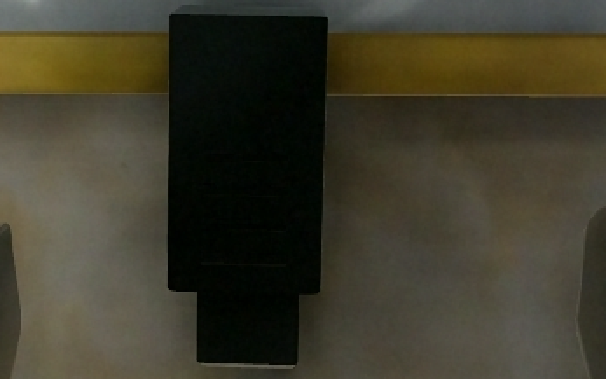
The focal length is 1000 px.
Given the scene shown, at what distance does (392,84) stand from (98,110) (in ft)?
0.148

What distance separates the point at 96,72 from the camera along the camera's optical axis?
0.304ft

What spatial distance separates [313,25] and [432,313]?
0.043 m

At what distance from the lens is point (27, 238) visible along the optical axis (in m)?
0.114

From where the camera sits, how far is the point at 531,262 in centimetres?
11.5

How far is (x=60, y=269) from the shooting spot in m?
0.112

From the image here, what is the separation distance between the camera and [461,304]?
11.2 centimetres

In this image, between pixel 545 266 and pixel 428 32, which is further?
pixel 545 266

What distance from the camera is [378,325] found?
11.1cm

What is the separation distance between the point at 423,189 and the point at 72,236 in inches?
1.64

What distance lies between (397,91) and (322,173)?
0.61 inches

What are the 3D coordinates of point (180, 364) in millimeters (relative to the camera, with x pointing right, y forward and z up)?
(-13, 107, -19)

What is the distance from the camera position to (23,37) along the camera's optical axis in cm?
9.2

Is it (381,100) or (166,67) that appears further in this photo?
(381,100)

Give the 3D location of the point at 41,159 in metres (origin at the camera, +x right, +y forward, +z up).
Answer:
(-0.032, 0.119, 0.004)

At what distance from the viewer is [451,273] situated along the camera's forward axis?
0.374ft

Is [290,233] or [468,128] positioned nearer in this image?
[290,233]

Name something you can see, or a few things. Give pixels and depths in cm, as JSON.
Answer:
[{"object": "black holder", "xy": [266, 163], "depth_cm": 8.2}]
